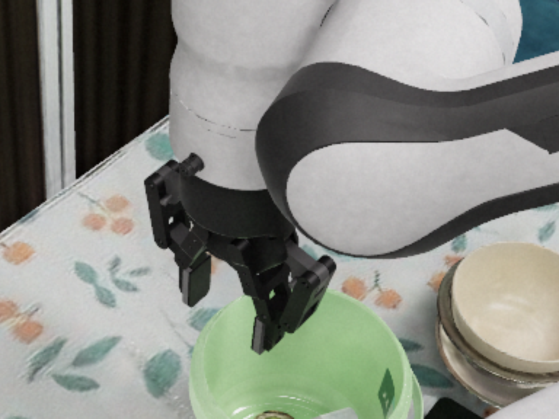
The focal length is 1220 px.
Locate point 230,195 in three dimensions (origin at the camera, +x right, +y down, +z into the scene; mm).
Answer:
(-28, -8, 690)

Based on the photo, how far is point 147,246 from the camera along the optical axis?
3.315ft

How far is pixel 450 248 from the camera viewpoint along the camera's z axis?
1045 mm

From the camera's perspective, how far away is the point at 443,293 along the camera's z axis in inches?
37.26

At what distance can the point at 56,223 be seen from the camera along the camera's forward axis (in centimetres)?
101.7

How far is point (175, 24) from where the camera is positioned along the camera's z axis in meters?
0.629

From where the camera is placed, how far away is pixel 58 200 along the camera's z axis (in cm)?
103.6

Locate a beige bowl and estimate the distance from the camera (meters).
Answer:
(516, 304), 0.988 meters

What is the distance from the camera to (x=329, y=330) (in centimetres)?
86.6

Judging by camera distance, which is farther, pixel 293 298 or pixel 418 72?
pixel 293 298

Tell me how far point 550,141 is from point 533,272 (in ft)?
1.636

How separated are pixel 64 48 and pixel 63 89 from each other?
0.050 meters

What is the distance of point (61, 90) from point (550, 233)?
1.584 feet

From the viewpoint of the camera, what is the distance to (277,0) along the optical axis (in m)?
0.587

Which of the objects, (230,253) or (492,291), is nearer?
(230,253)

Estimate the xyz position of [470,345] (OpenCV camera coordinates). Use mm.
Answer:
(143, 102, 914)

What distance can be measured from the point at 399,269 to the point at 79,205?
27.6 cm

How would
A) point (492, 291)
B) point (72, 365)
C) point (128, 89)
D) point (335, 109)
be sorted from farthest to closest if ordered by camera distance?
point (128, 89), point (492, 291), point (72, 365), point (335, 109)
